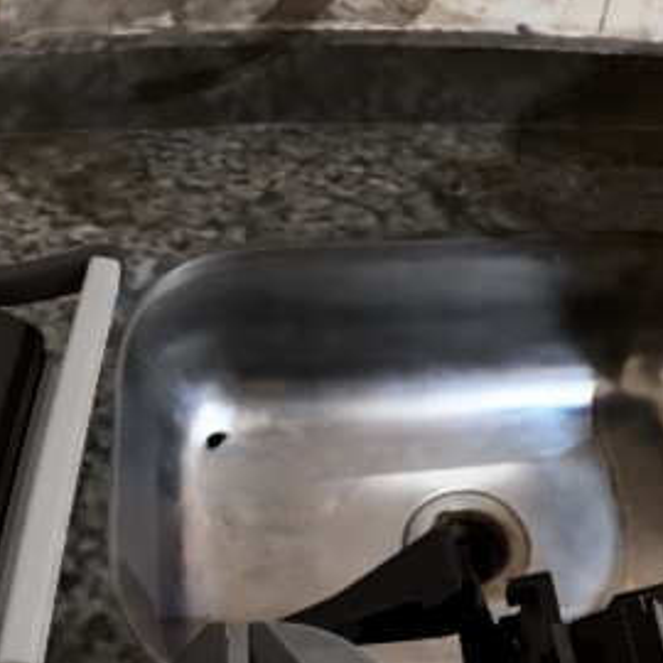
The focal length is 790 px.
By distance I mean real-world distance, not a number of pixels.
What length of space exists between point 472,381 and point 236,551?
0.749ft

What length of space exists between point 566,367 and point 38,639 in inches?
19.48

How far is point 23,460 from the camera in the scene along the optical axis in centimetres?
34.8

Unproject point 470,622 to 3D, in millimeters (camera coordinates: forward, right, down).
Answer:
(278, 53, 108)

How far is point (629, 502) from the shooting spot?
1.919 feet

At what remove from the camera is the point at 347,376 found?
60.7 cm

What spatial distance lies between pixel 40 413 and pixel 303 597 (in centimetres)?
24.2

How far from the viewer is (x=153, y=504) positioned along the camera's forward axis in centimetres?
50.3

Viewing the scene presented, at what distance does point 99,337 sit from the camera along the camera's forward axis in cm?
32.3

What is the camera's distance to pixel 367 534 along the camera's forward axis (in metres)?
0.562

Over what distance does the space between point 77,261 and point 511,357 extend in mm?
378

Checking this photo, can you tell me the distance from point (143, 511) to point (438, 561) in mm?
267

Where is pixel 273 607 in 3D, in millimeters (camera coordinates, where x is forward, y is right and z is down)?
(513, -36, 188)

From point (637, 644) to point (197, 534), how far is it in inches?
16.52

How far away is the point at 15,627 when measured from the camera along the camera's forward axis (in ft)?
0.772

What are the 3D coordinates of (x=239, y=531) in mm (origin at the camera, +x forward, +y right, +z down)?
(547, -63, 143)

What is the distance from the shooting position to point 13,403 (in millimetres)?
340

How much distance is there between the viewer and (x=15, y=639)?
0.233 m
